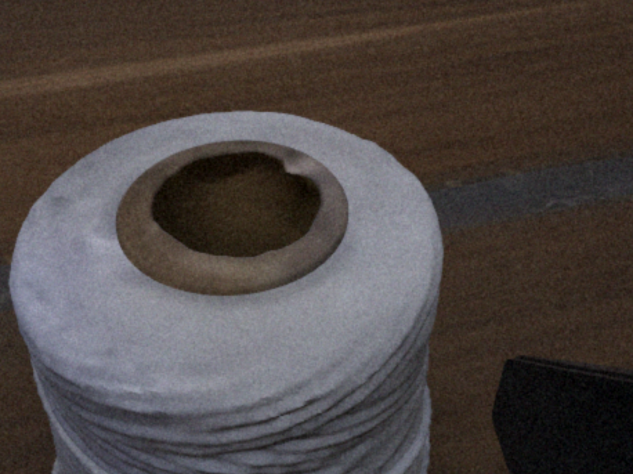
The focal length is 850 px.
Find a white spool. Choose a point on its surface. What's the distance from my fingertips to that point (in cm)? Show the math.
Where the fingertips would meet: at (222, 384), depth ≈ 11.3 cm
White spool: at (184, 278), depth ≈ 8.7 cm
Forward = object depth - fingertip depth = 8.7 - 11.3 = -2.6 cm
Right of the fingertips ≈ -0.4 cm
Down from the fingertips ≈ -1.8 cm
Total distance = sqrt(forward^2 + right^2 + down^2) = sqrt((-2.6)^2 + (-0.4)^2 + (-1.8)^2) = 3.2 cm
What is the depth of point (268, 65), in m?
0.310
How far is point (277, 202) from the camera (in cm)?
10.9
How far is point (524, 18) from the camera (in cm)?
32.8
